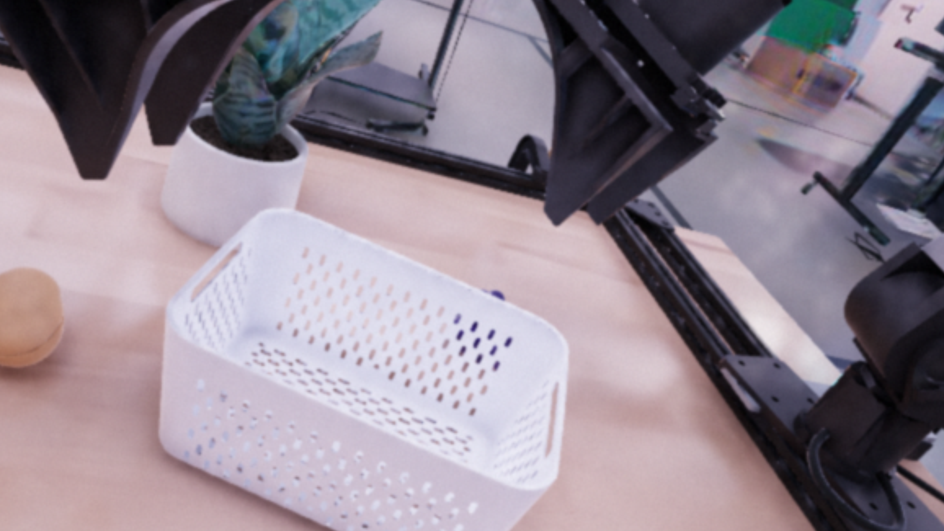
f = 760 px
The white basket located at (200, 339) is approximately 7.9 in in width.
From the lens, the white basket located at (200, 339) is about 15.9 in away.
